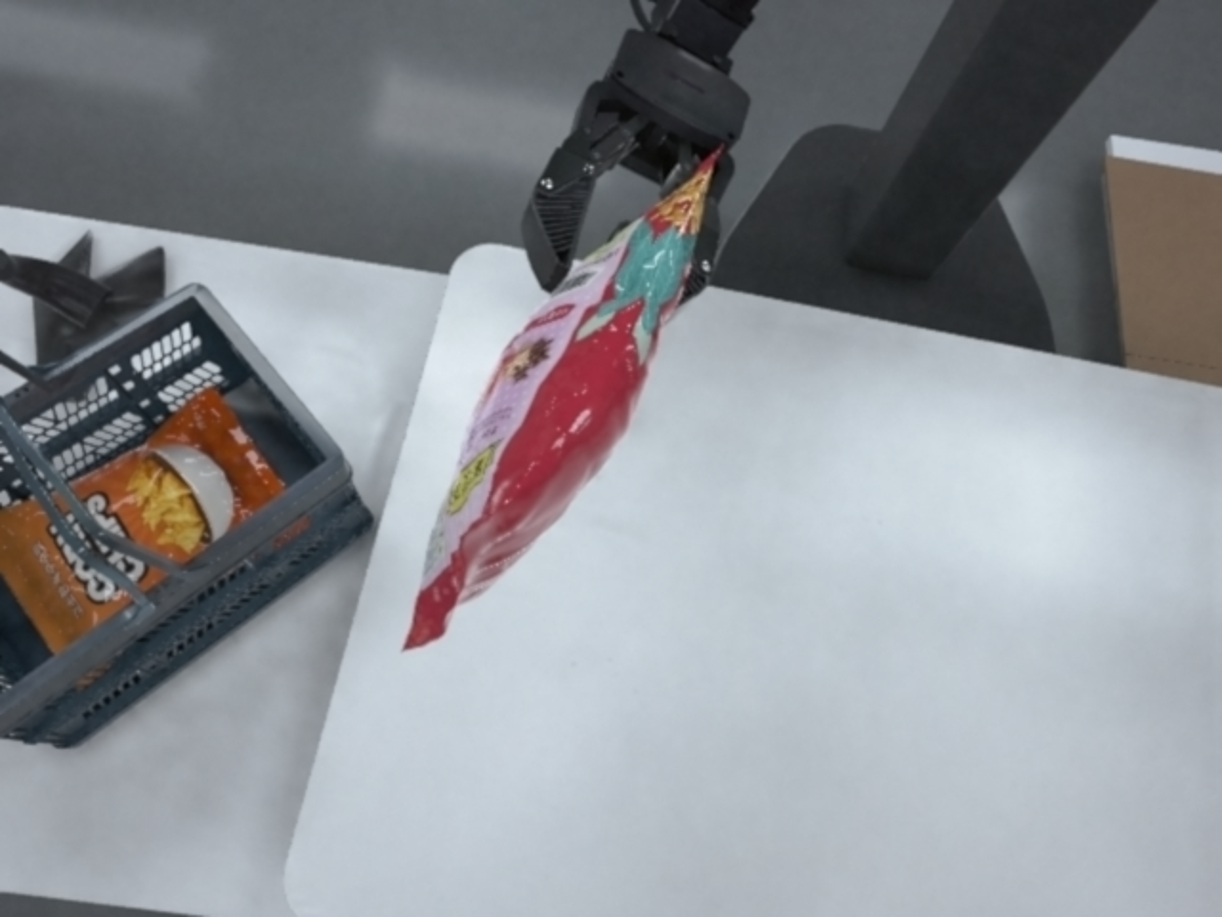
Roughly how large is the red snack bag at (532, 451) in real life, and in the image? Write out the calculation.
Physical span ≈ 21.6 cm
Endpoints: (440, 637), (657, 204)
Apparent span = √((657 - 440)² + (637 - 204)²) = 484 px
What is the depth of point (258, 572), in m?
0.706
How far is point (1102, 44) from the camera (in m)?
0.999
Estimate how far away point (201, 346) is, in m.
0.764
